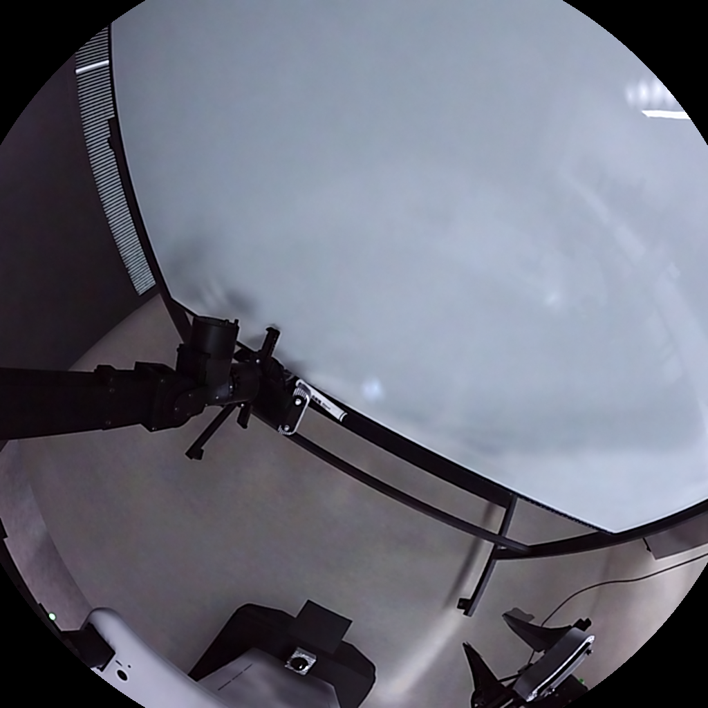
Give me the direct distance from pixel (179,377) to pixel (74,372). (Unit: cm) -> In the real scene, pixel (179,377) and pixel (74,372) are separated by 11cm, point to point.
If you measured from the camera, would pixel (124,167) or pixel (86,307) be closer? -> Weighing pixel (124,167) against pixel (86,307) for camera distance, the nearer is pixel (124,167).
Estimate the real-world distance between pixel (86,307) and pixel (89,230). (Unit: cm) -> Pixel (86,307) and pixel (89,230) sit about 47cm from each other.
Compute the depth of pixel (179,377) in camera coordinates. (Unit: cm) -> The camera is separated from pixel (179,377) by 26cm.
Compute the depth of pixel (89,230) in camera coordinates. (Unit: cm) -> The estimated depth of pixel (89,230) from the camera is 96cm.
